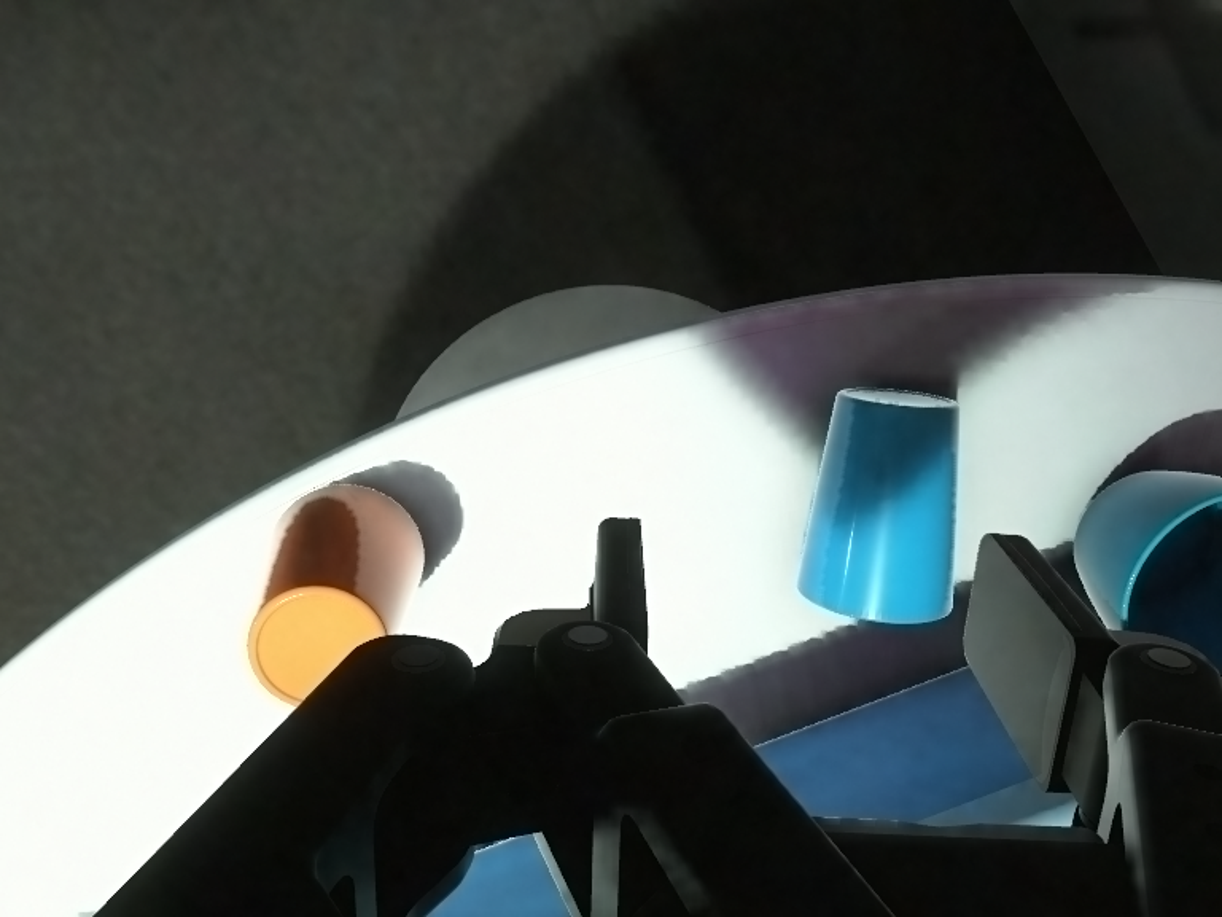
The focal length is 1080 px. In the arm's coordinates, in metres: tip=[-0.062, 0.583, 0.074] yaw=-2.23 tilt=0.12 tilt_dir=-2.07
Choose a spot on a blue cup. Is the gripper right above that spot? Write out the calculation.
Blue cup: pixel (872, 546)
Where the gripper would land: (676, 388)
Error right in the picture ≈ 0.044 m
Error up in the picture ≈ -0.031 m
Picture right, in the arm's axes = (cos(yaw), sin(yaw)) = (cos(-2.23), sin(-2.23)) = (-0.612, -0.790)
Picture up, in the arm's axes = (-sin(yaw), cos(yaw)) = (0.790, -0.612)
Move = error right × picture right + error up × picture up = 0.044 × (-0.612, -0.790) + (-0.031) × (0.790, -0.612) = (-0.051, -0.016) m
Goal = tip + move = (-0.062, 0.583) + (-0.051, -0.016) = (-0.113, 0.567) m
Length of the move = √((-0.051)² + (-0.016)²) = 0.053 m
Lined up (within 0.02 m)? 0.053 ≥ 0.02, so no
